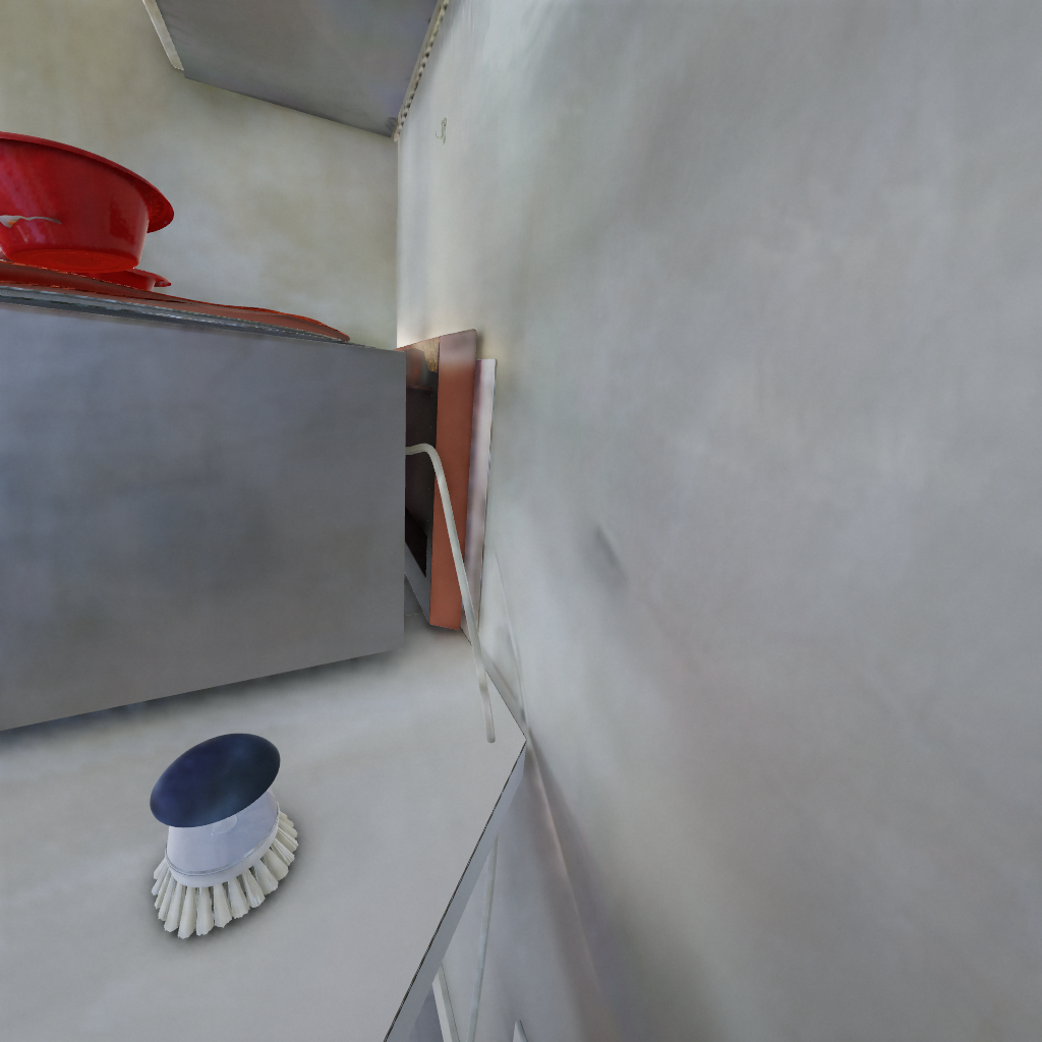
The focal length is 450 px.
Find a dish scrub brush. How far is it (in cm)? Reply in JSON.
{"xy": [238, 826], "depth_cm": 23.4}
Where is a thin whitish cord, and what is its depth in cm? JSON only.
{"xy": [489, 733], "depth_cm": 37.3}
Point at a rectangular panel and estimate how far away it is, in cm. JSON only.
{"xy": [476, 515], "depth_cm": 47.7}
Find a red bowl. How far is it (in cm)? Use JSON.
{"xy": [122, 213], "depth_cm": 34.9}
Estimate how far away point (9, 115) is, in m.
0.601
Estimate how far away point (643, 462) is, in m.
0.236
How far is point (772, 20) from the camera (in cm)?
16.2
